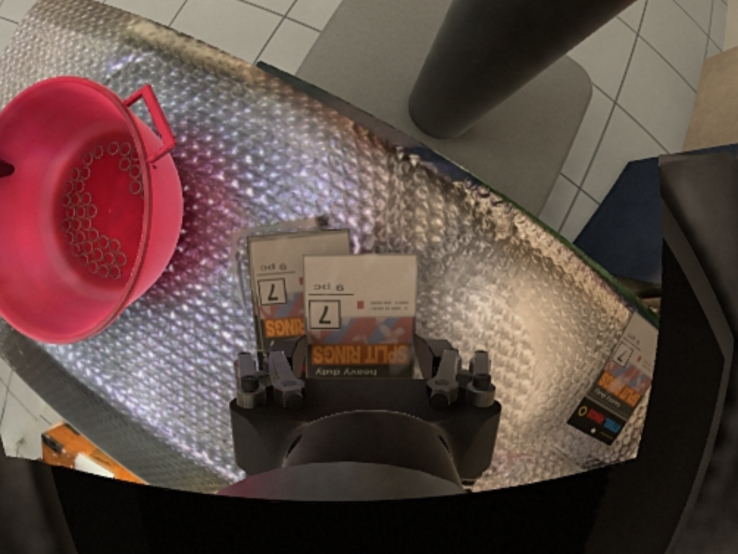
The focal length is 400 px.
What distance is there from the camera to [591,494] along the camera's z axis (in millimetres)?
16

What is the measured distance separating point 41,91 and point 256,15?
95.1 cm

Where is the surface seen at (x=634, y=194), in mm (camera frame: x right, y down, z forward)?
(701, -208, 865)

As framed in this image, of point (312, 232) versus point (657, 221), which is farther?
point (657, 221)

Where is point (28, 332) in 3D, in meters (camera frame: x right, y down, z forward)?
(-0.214, 0.037, 0.183)

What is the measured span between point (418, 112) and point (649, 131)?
89.0 cm

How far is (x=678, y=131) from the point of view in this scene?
98.2cm

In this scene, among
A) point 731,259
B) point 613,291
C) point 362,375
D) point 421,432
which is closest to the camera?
point 731,259

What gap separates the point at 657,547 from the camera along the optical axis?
1.7 centimetres

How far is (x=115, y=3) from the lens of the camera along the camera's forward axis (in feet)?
2.801

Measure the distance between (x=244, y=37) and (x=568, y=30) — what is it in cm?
94.1

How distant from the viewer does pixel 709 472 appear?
16 millimetres

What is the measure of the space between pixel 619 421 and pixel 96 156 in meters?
0.499

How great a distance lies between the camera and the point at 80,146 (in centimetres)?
24.1

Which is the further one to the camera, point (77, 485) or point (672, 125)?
point (672, 125)

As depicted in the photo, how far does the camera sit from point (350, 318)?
23.7cm

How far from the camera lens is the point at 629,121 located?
97.4 centimetres
